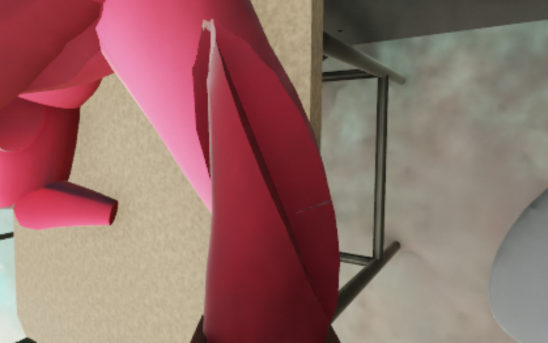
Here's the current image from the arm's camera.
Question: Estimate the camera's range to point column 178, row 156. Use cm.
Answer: About 11.9 centimetres.

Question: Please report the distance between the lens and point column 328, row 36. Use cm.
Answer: About 25.6 centimetres.

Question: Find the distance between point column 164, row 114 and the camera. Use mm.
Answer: About 119 millimetres.

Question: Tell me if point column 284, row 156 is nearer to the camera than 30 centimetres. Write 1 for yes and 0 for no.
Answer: 1

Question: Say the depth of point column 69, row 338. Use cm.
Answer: About 27.0 centimetres.

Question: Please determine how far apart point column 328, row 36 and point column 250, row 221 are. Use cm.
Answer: About 20.2 centimetres.

